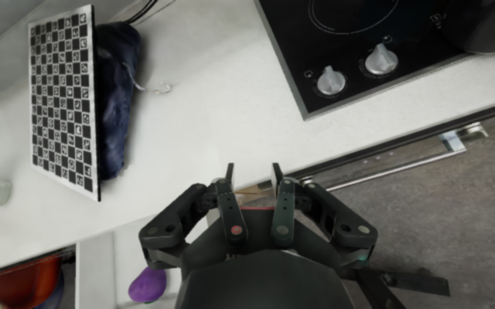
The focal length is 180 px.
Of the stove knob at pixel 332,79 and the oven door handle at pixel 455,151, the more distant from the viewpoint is the oven door handle.
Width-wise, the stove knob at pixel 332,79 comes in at 41 mm.
